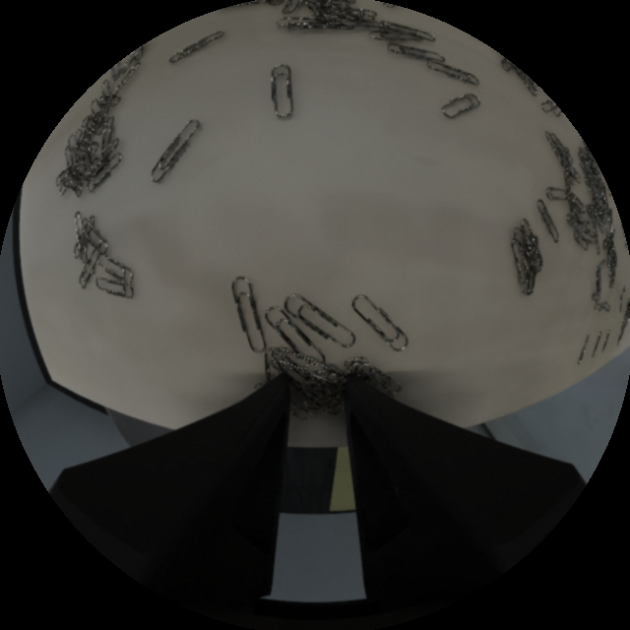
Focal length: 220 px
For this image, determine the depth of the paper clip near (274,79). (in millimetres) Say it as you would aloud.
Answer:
Forty-five millimetres
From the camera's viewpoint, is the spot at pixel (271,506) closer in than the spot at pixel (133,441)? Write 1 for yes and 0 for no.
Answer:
1
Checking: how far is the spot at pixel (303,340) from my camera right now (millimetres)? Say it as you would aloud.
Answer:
Seventy-seven millimetres
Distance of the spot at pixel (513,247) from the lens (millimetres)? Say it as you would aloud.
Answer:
Sixty-four millimetres
